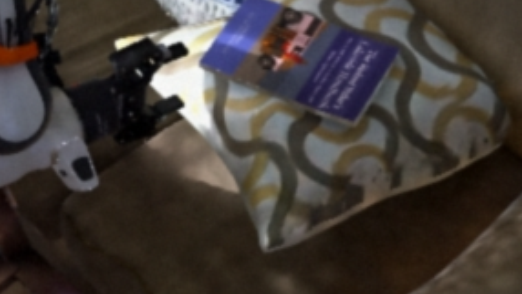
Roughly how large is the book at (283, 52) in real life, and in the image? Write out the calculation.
Real size ≈ 23.7 cm
Edge pixels: (220, 29), (378, 89)
Size in pixels = √((378 - 220)² + (89 - 29)²) = 169 px
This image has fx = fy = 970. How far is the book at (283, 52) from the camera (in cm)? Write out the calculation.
Depth = focal length × real size / size in pixels = 970 × 23.7 / 169 = 136.0 cm
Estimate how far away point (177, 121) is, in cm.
163.4
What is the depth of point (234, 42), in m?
1.34
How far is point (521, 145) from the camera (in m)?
1.45
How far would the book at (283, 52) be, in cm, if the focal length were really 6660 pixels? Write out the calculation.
Depth = focal length × real size / size in pixels = 6660 × 23.7 / 169 = 934.0 cm
